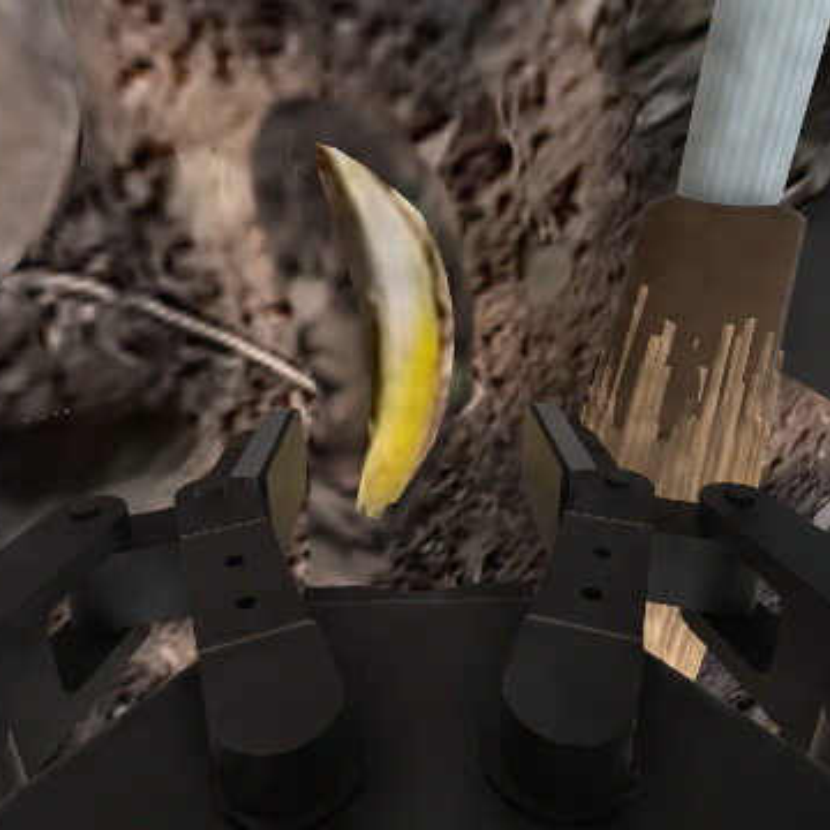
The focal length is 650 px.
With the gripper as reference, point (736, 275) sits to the right.
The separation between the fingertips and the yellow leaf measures fifty millimetres.
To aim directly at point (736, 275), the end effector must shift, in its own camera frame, up.
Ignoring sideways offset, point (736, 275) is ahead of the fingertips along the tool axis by sixteen millimetres.
